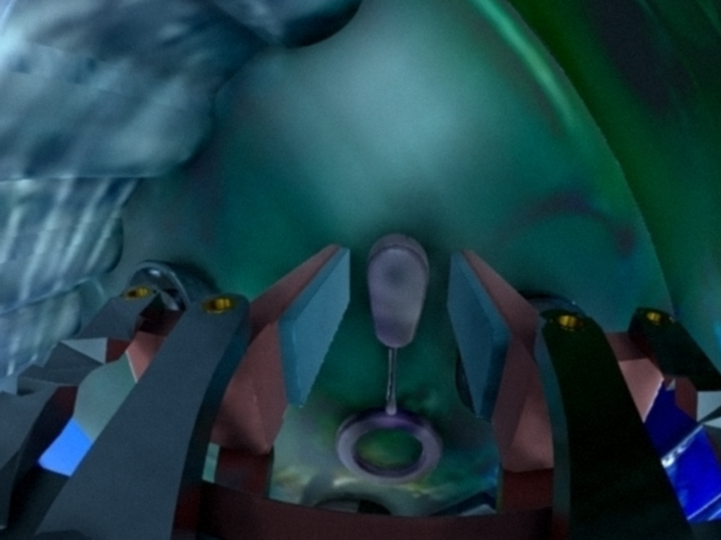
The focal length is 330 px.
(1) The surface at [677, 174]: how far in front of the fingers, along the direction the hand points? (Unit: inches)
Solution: Approx. 0.6 in
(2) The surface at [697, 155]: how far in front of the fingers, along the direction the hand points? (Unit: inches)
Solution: Approx. 0.6 in
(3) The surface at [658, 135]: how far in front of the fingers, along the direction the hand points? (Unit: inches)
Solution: Approx. 0.6 in
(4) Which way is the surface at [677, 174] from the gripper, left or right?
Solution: Right
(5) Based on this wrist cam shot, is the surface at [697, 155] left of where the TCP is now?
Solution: No
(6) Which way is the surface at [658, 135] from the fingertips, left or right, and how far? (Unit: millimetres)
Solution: 115 mm right
